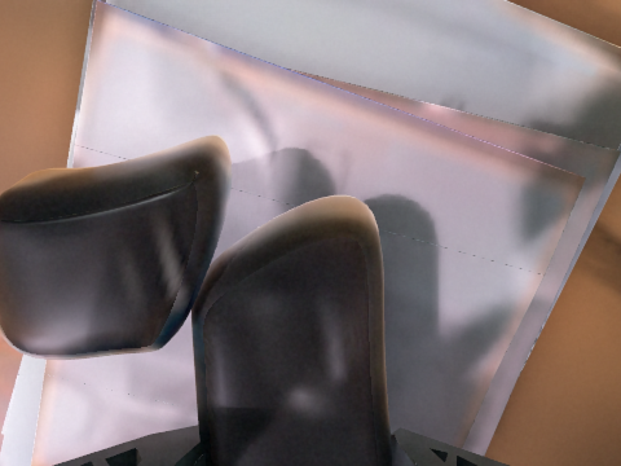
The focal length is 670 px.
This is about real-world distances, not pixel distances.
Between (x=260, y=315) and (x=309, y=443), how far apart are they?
0.93 inches

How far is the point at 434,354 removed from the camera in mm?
147

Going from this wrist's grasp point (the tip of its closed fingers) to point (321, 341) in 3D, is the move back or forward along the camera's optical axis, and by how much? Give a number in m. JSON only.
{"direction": "back", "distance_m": 0.022}

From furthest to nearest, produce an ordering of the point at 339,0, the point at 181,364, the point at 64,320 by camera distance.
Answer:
the point at 181,364
the point at 339,0
the point at 64,320

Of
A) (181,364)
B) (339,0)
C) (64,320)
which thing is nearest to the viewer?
(64,320)

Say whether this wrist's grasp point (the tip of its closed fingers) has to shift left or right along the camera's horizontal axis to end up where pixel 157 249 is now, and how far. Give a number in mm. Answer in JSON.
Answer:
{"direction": "left", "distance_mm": 19}

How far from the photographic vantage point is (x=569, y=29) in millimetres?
125

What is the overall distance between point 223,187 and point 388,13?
5.5 cm

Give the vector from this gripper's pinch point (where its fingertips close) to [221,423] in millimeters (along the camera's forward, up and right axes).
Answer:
(-15, 10, -12)

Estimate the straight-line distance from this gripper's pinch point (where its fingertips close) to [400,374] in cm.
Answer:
3.7

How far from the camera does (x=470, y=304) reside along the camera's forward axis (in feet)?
0.464

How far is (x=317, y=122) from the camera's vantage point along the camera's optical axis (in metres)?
0.128

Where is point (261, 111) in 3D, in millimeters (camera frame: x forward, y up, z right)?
(128, 23, -9)

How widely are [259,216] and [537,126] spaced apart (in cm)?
5.8

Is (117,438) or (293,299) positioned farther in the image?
(117,438)

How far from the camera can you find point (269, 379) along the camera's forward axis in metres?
0.102

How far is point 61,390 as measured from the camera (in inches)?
5.99

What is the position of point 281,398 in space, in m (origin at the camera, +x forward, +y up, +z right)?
(0.103, -0.025, -0.004)

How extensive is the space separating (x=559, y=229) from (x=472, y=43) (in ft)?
0.136

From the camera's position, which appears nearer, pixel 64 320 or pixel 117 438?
pixel 64 320

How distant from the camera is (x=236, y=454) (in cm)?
10.8

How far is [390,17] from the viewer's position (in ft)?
0.412

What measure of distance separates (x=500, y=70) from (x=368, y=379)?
0.066 metres

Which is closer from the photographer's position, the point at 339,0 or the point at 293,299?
the point at 293,299

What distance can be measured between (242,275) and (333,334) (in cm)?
1.6

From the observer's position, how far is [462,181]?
0.432ft

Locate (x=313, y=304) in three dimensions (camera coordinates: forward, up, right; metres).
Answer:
(0.097, -0.010, 0.000)
